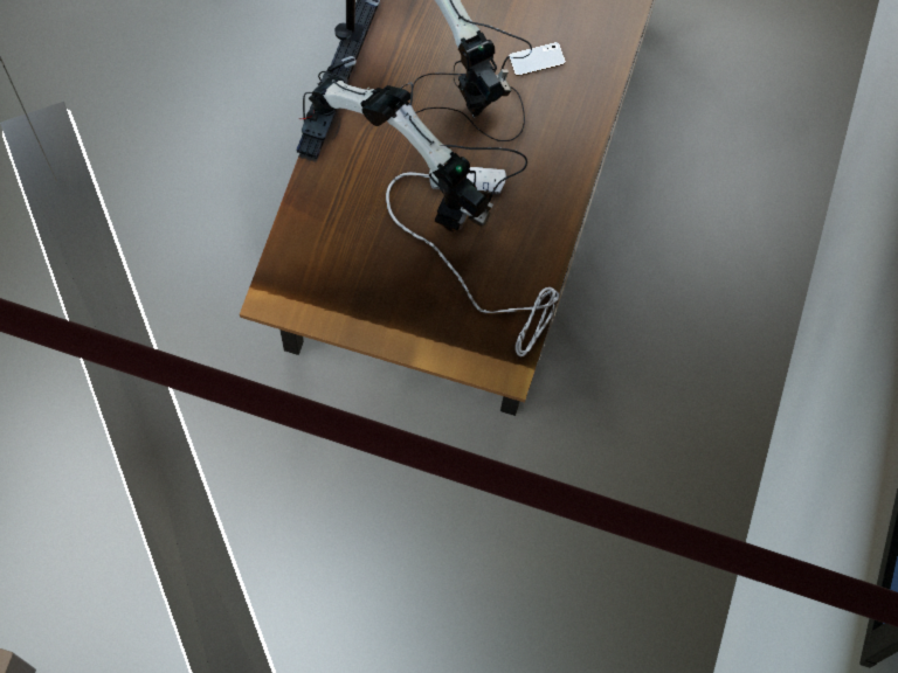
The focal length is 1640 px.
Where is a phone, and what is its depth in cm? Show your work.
Location: (541, 57)
Edges: (512, 65), (562, 53)
Span in the image = √((562 − 512)² + (65 − 53)²) = 51 px
Actual span ≈ 14.8 cm
Depth = focal length × actual span ÷ span in the image = 1640 × 14.8 ÷ 51 = 475.9 cm
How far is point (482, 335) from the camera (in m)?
4.335
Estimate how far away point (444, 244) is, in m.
4.421
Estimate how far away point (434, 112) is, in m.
4.556
